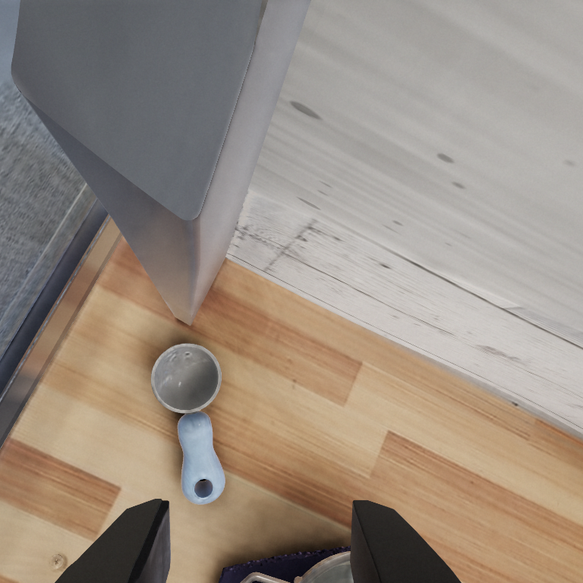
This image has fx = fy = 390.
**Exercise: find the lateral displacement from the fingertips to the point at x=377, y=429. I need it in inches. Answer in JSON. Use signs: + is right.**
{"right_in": 2.8}

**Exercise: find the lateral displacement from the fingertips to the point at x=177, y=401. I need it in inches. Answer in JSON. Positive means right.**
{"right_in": -1.7}

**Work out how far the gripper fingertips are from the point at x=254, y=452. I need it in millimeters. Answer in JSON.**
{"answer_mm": 108}

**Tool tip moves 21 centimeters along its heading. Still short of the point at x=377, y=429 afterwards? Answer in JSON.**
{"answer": false}

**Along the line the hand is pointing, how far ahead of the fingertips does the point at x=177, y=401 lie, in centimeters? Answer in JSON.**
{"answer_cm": 9.3}

